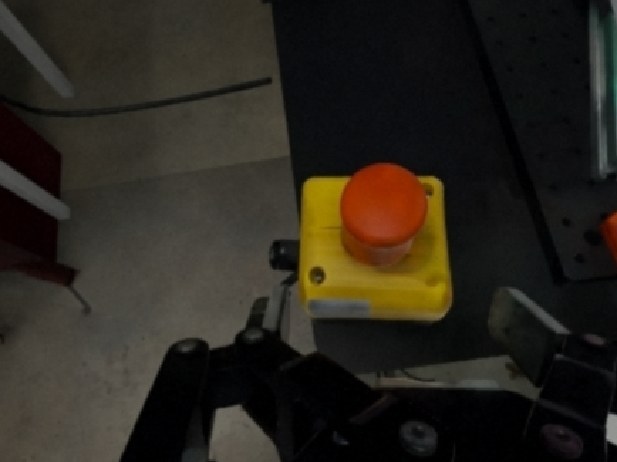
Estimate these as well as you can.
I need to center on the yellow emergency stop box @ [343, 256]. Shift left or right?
left
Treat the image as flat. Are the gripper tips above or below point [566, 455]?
above
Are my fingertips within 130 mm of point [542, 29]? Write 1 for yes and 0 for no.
0
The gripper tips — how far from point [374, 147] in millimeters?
149 mm
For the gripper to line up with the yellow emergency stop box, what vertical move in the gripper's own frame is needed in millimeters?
9 mm up
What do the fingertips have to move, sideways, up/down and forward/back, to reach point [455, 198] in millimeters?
68 mm to the right; 22 mm up; 109 mm forward
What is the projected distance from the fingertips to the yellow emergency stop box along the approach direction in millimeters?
23 mm
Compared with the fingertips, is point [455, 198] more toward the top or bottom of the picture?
top
